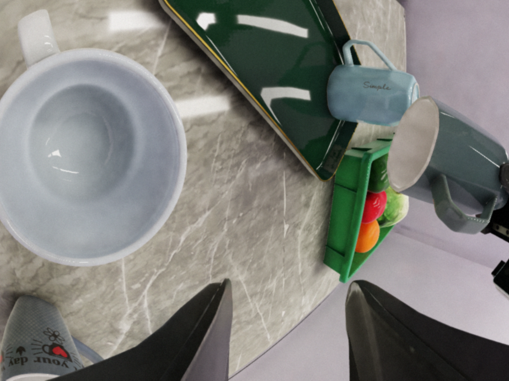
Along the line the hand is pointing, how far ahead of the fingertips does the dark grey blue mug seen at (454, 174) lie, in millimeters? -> 72 mm
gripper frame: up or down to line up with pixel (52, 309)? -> Down
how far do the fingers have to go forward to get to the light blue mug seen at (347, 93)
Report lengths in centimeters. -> 22.0 cm
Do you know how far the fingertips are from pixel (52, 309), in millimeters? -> 196 mm
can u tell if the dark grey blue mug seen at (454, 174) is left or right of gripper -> Right
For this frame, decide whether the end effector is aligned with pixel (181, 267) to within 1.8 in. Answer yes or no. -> No
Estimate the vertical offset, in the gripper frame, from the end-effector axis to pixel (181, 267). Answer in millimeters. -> 40 mm down
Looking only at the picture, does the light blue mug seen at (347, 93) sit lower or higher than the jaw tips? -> Higher
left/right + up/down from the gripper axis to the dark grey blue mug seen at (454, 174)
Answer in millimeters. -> 125 mm right, 48 mm up
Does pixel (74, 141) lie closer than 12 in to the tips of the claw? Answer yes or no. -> Yes
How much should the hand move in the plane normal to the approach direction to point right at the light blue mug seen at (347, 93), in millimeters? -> 99 mm right, 159 mm up
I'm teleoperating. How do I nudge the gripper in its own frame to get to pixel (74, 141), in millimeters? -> 124 mm left, 68 mm up, 54 mm forward
